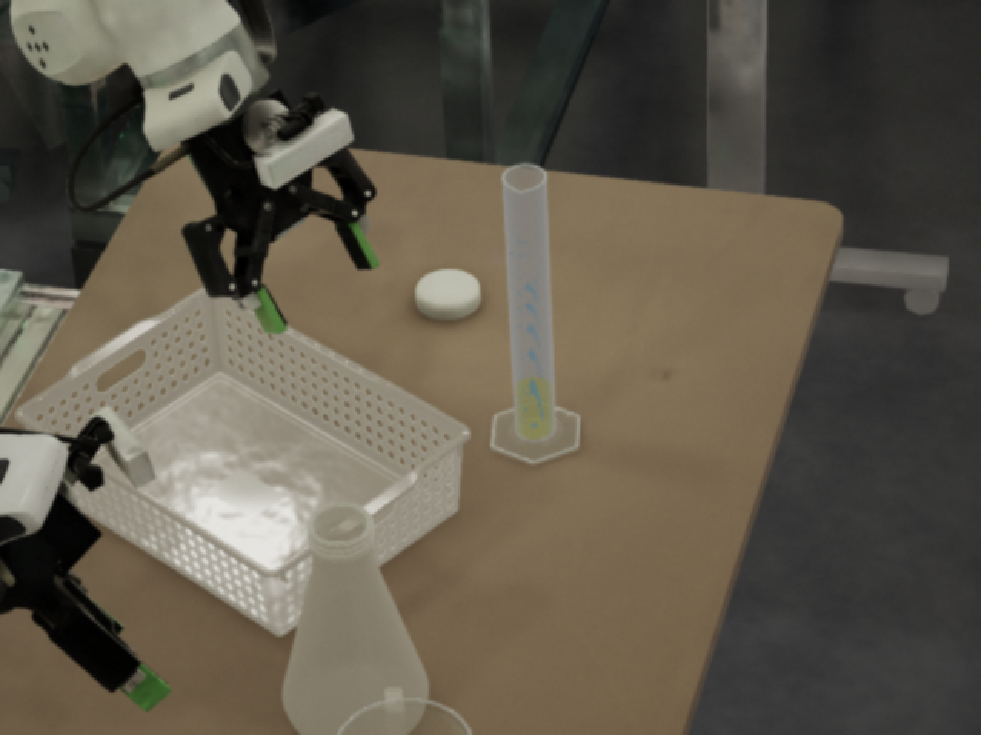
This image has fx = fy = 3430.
[request] How wide is the small white round disc located at (454, 291), for grasping purposes?
[reply] Roughly 0.05 m
[request] What's the depth to the graduated measuring cylinder?
[reply] Roughly 2.63 m
